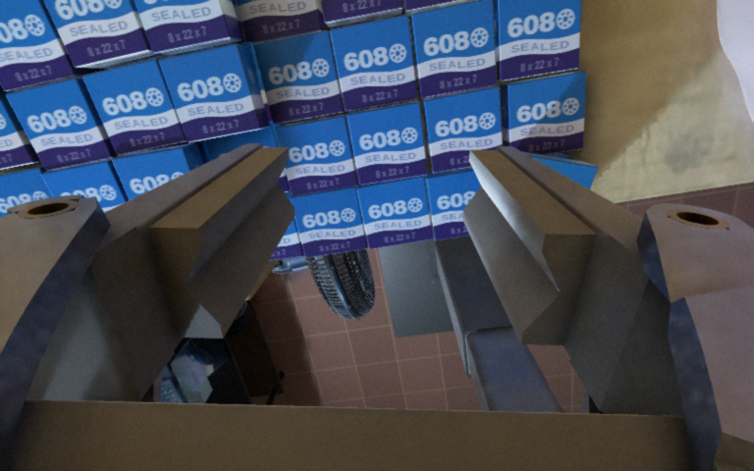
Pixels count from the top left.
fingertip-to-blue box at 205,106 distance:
10 centimetres
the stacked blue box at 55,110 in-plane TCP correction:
left 15 centimetres, up 1 centimetre
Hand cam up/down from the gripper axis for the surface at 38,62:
up
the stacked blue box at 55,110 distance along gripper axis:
6 centimetres
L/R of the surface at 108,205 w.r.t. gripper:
left
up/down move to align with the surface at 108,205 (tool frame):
down 3 centimetres
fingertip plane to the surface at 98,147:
6 centimetres
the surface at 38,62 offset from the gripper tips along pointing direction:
6 centimetres
